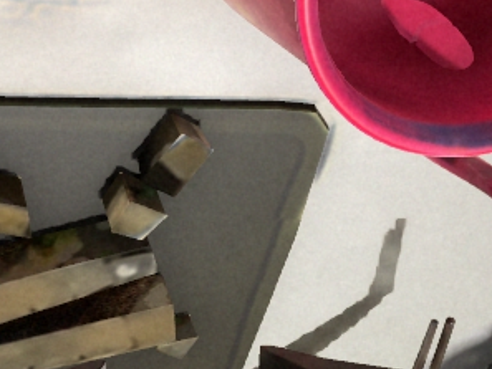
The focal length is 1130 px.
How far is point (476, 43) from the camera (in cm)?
27.6
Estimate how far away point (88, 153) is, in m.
0.348
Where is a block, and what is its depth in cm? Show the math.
Location: (192, 149)
Edge pixels: (151, 186), (196, 125)
Span in the image = sqrt((196 - 151)^2 + (186 - 125)^2) = 76 px
True span: about 2.4 cm
Distance from the camera = focal length * true span / span in the image = 1130 * 2.4 / 76 = 35.7 cm
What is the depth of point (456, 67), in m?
0.270
